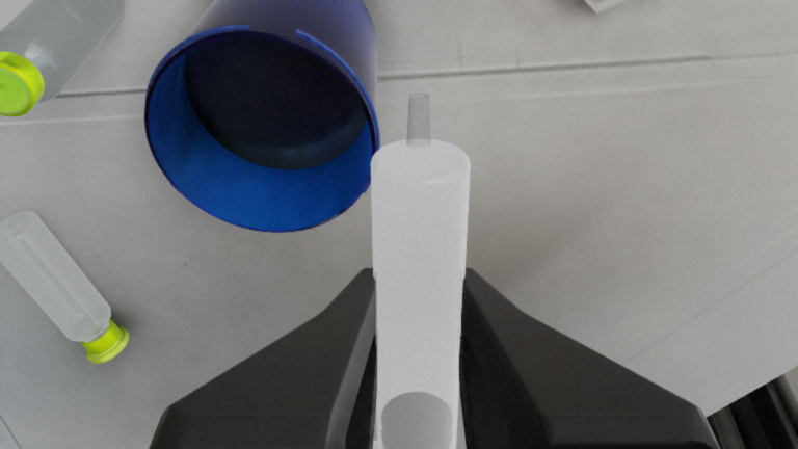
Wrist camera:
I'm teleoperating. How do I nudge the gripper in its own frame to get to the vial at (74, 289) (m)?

Go 0.122 m to the left, 0.068 m down and 0.095 m forward.

